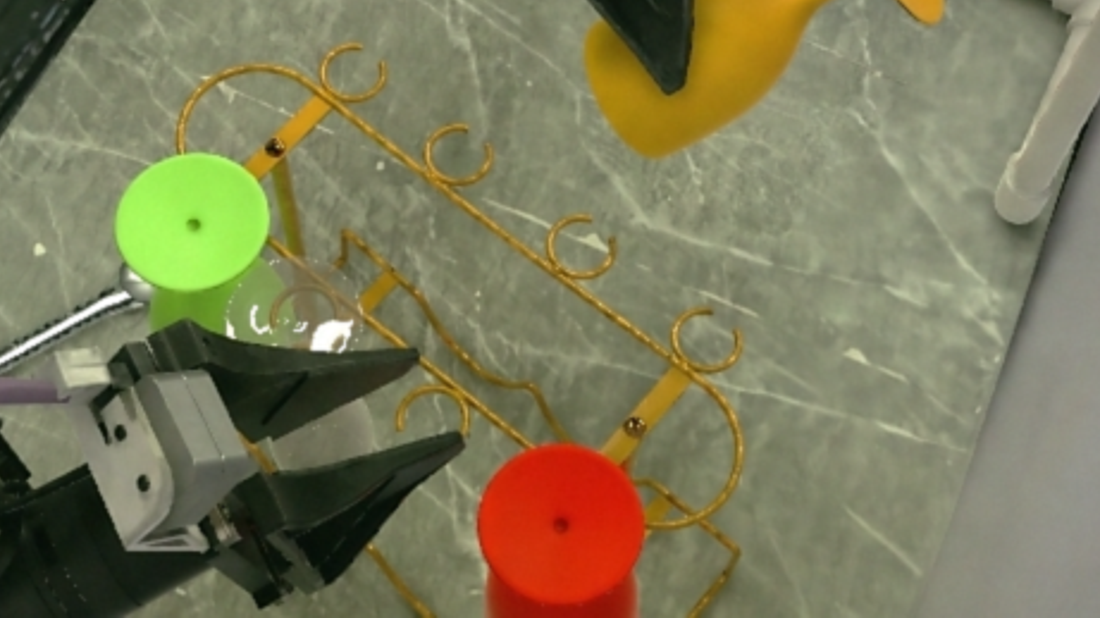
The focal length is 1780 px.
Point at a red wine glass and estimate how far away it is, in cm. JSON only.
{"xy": [557, 561], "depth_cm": 80.4}
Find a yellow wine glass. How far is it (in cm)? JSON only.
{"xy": [724, 46], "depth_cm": 89.1}
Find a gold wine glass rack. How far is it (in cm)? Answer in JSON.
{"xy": [626, 447], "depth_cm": 83.2}
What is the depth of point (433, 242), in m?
1.25
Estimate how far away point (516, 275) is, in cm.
123.9
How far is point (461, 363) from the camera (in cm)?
120.7
